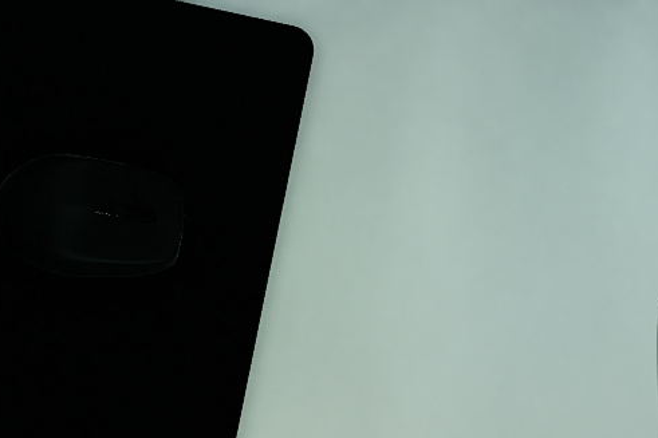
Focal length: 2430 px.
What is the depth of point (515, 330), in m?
1.304
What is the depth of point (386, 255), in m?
1.306
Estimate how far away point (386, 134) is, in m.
1.321
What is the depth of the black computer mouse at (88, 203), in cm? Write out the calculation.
True size ≈ 6.4 cm
Opposite edges: (88, 155), (88, 277)
Size in pixels = 277 - 155 = 122 px
Distance = focal length · true size / size in pixels = 2430 · 6.4 / 122 = 127.5 cm
